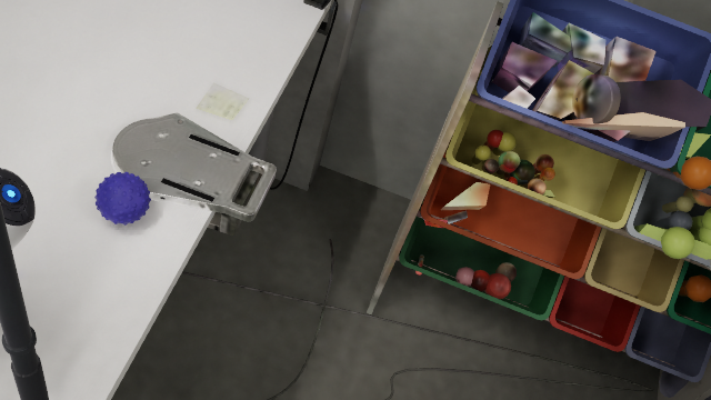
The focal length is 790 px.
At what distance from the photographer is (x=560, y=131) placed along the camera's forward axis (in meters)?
1.588

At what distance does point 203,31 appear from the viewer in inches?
63.50

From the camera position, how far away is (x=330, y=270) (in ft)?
7.256

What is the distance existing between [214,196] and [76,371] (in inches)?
14.44

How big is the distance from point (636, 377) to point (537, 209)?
62.8cm

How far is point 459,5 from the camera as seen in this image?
72.77 inches

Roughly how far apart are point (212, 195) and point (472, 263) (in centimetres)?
96.1

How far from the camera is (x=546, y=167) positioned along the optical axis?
167.6cm

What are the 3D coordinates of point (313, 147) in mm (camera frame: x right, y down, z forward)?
(-116, -147, 2204)

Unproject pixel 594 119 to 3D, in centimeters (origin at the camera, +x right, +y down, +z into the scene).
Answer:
(44.2, -14.9, 146.2)

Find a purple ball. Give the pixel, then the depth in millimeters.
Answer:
(123,189), 1249 millimeters

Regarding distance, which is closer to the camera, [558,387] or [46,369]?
[46,369]

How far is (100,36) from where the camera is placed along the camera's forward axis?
154.9 centimetres

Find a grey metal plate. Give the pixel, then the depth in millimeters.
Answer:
(172, 141), 1403 millimeters

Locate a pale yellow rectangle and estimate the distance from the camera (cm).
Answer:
(211,101), 150.2 cm

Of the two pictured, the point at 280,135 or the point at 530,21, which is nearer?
the point at 530,21

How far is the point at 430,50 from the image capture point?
77.67 inches

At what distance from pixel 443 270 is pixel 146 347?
791 millimetres

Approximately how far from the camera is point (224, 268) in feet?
7.050

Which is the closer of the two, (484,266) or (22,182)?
(22,182)
